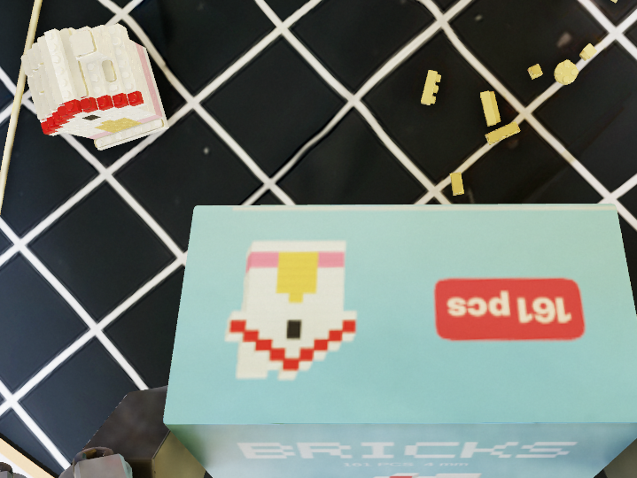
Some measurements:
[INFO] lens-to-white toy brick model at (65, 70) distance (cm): 25.3
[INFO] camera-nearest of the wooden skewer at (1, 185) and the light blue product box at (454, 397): light blue product box
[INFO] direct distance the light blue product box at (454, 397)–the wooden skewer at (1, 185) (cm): 23.2
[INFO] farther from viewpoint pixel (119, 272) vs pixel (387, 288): pixel (119, 272)
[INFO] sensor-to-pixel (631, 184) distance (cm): 26.3
